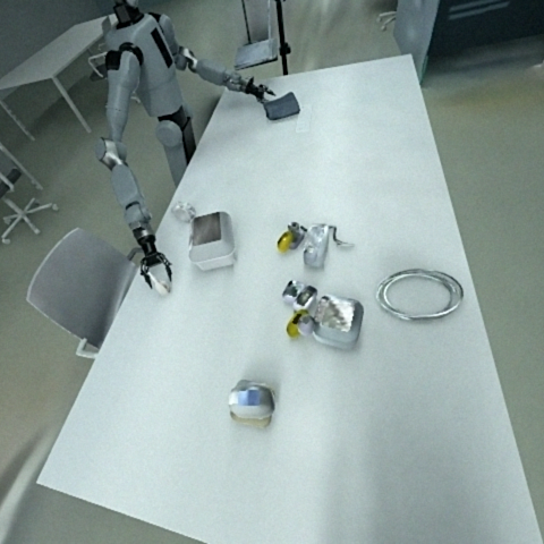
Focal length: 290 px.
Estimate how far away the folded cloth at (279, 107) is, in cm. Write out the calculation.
Physical size ~ 18.2 cm
Edge pixels: (266, 112), (297, 101)
Size in the image = sqrt((297 - 266)**2 + (112 - 101)**2) = 33 px
Depth = focal length * physical size / size in the image = 290 * 18.2 / 33 = 159.9 cm
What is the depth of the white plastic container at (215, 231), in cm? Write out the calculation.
Physical size ~ 16.3 cm
Edge pixels: (189, 241), (232, 231)
Size in the image = sqrt((232 - 189)**2 + (241 - 231)**2) = 44 px
Depth = focal length * physical size / size in the image = 290 * 16.3 / 44 = 107.4 cm
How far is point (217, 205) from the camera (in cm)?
136.7
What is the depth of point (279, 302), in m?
0.99
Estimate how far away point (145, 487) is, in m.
0.77
